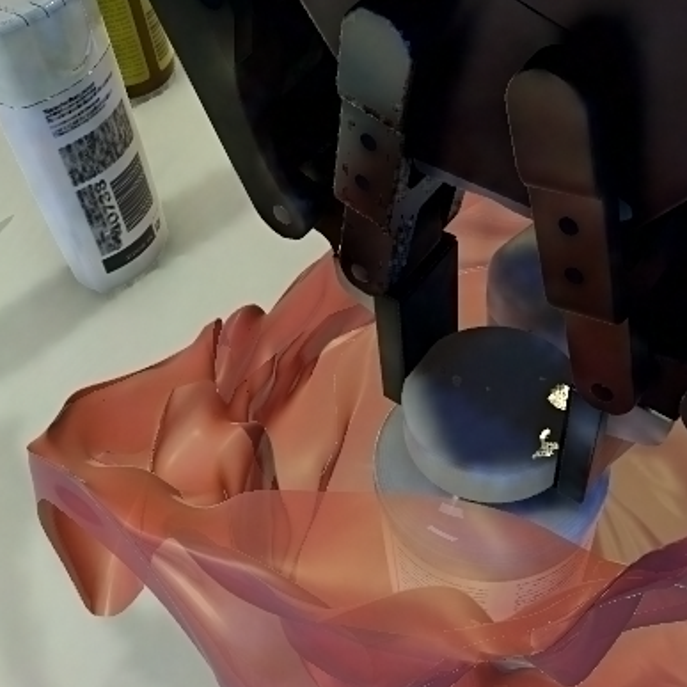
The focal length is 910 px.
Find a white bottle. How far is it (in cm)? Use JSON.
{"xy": [110, 171], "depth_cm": 33.9}
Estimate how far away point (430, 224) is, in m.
0.178
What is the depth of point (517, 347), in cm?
20.0
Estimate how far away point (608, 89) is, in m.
0.109
